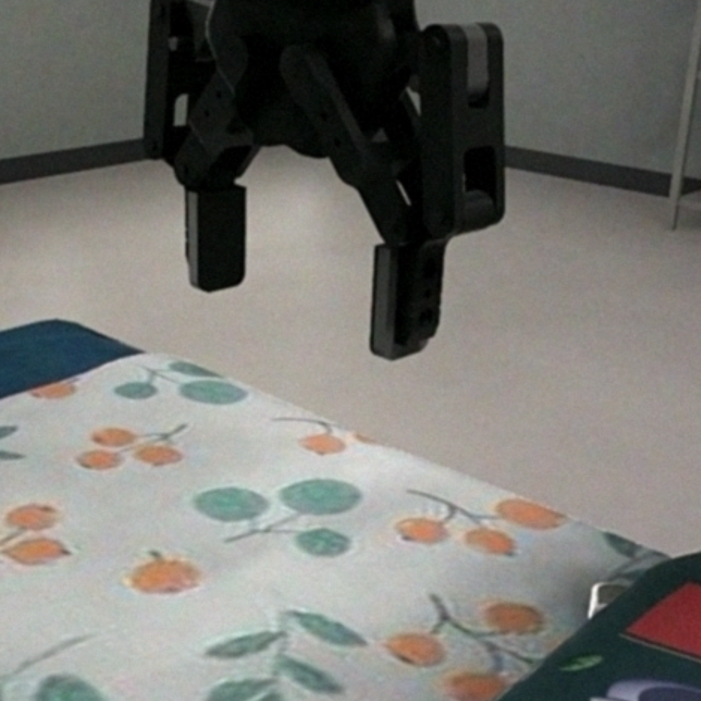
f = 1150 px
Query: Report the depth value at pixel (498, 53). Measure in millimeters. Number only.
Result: 335
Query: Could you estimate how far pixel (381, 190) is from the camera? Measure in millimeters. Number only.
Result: 350
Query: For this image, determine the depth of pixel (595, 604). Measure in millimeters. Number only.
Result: 399
